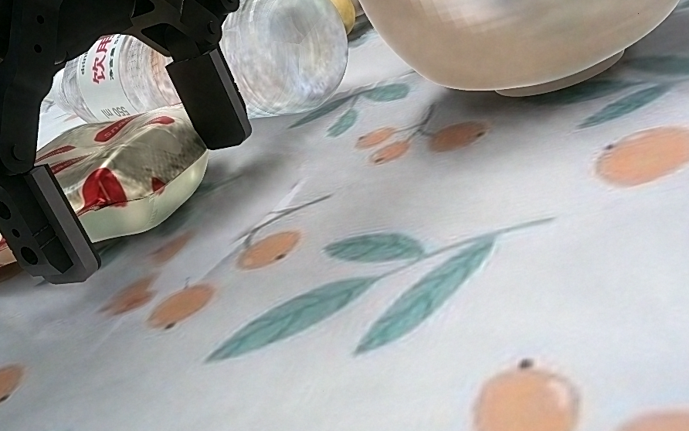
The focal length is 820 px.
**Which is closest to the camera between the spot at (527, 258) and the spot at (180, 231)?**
spot at (527, 258)

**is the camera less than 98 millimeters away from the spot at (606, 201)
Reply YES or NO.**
NO.

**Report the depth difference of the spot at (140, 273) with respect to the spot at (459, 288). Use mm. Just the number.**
83

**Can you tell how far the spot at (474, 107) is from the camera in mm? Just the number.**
295

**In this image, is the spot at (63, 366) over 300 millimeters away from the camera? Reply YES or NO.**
NO.

